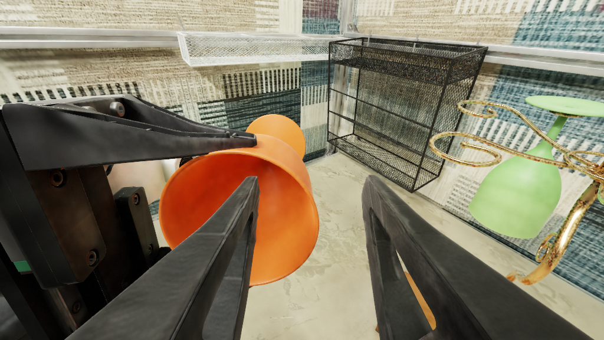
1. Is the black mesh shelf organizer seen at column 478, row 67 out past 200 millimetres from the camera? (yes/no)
Yes
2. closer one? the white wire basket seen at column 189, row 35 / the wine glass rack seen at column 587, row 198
wine glass rack
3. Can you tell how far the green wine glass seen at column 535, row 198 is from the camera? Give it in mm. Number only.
270
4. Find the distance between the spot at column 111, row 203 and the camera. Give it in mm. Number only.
125
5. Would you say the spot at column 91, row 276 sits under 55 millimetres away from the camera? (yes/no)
No
